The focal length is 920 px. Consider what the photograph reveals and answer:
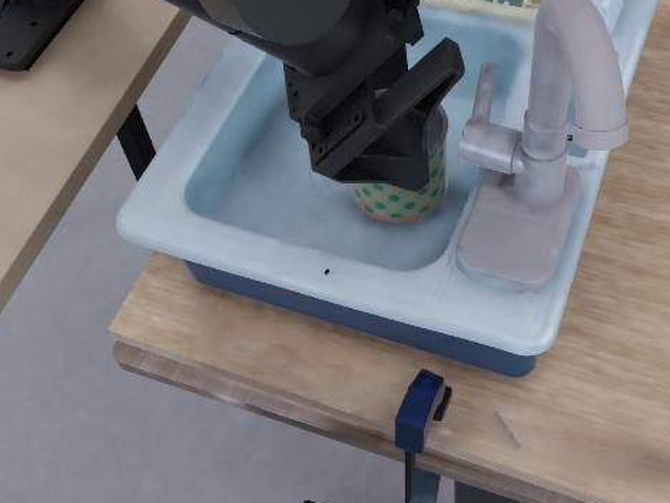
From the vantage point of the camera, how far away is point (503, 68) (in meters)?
0.639

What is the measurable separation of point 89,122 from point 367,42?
14.90 inches

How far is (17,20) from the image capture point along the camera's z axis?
2.731ft

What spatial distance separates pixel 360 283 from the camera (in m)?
0.514

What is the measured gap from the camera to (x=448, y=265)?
1.686ft

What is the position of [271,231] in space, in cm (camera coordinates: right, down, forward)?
(-4.2, -1.3, 61.1)

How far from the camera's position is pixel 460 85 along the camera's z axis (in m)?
0.661

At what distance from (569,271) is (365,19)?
17.4 cm

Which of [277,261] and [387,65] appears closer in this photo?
[277,261]

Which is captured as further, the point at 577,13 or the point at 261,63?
the point at 261,63

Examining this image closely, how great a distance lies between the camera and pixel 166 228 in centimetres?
55.1

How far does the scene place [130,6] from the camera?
85.4 cm

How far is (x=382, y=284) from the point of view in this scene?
1.679ft

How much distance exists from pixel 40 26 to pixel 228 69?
0.286 m

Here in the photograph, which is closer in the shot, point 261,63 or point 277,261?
point 277,261

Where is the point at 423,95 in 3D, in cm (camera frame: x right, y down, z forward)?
(4.4, -7.7, 45.9)

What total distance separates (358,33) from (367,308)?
0.147 metres

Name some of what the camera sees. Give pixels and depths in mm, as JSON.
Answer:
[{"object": "blue clamp", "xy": [423, 401], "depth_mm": 513}]
